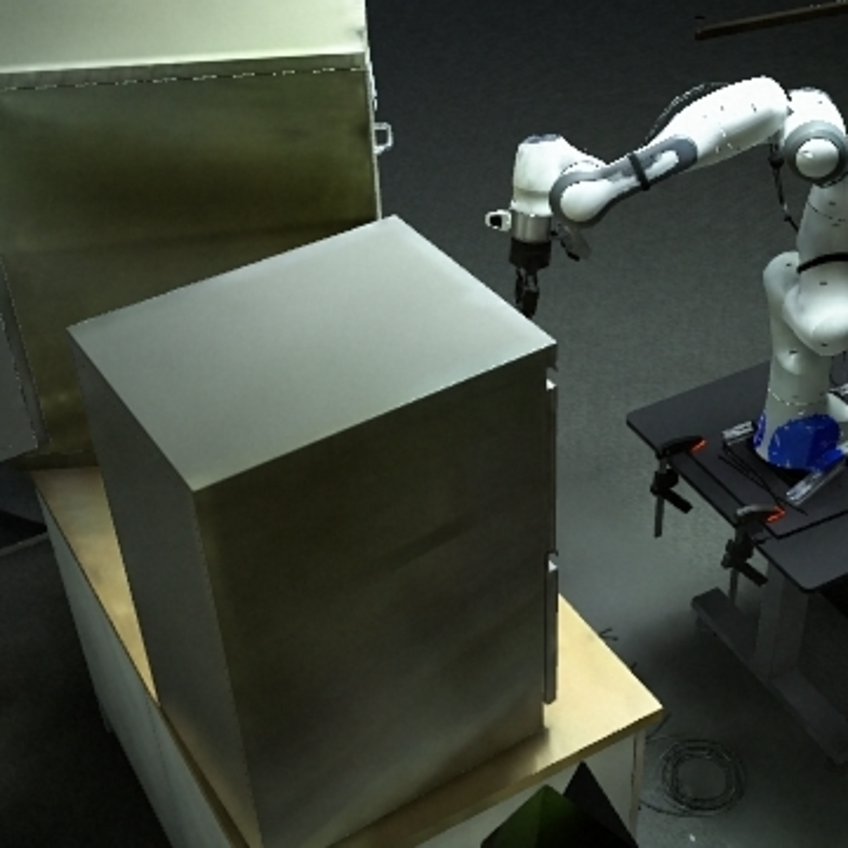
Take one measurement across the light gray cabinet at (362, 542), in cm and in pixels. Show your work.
Real size: about 77.4 cm
Endpoints: (289, 251), (425, 793)
Size in pixels = sqrt((425 - 289)^2 + (793 - 251)^2) = 559 px
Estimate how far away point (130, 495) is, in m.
1.743
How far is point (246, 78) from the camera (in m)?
2.143
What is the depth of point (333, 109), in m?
2.185
